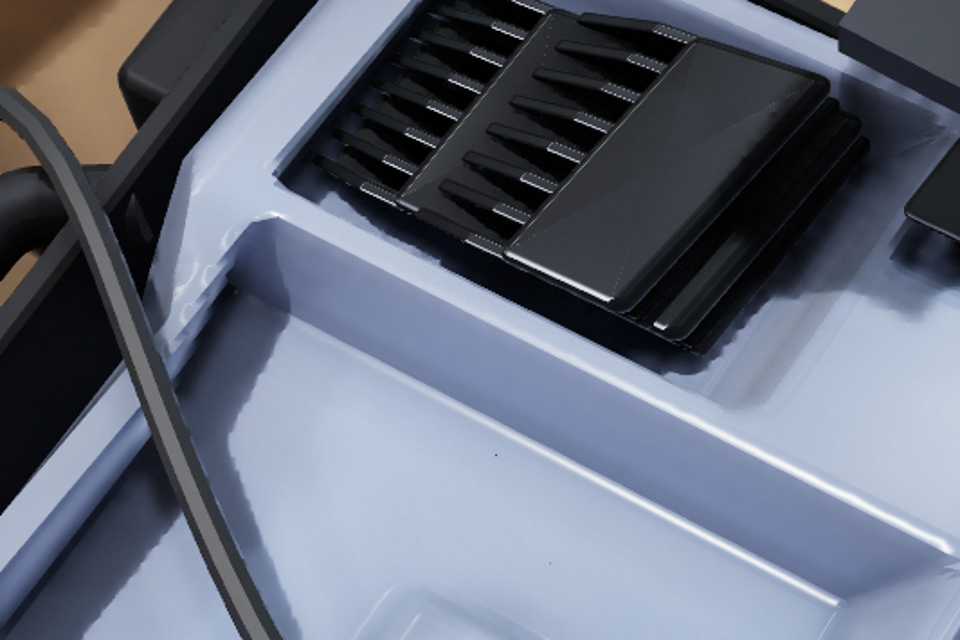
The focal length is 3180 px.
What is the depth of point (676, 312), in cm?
49.8
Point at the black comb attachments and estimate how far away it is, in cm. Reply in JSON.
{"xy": [584, 168], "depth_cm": 50.0}
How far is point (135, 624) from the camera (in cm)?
49.6
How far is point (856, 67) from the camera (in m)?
0.52
